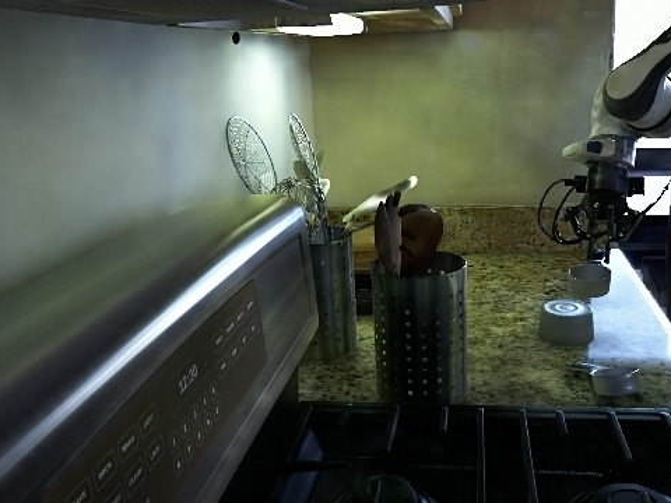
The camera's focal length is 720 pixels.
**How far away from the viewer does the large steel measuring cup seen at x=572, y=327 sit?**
41.4 inches

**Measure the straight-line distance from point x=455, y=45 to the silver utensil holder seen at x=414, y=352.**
33.2 inches

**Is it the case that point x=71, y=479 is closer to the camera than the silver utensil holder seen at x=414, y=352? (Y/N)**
Y

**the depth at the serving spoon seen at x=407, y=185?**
41.2 inches

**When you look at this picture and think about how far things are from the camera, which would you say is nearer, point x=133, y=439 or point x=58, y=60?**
point x=133, y=439

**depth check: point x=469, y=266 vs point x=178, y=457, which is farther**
point x=469, y=266

